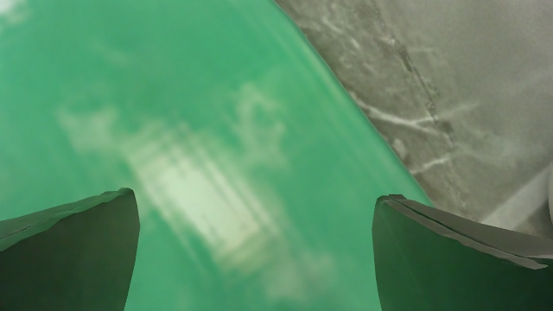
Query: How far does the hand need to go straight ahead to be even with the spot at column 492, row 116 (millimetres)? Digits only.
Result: 131
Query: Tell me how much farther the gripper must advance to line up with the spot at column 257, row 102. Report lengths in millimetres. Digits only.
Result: 111
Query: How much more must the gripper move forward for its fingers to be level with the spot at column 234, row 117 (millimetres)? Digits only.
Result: 104
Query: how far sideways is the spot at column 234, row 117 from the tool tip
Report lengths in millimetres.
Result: left 13
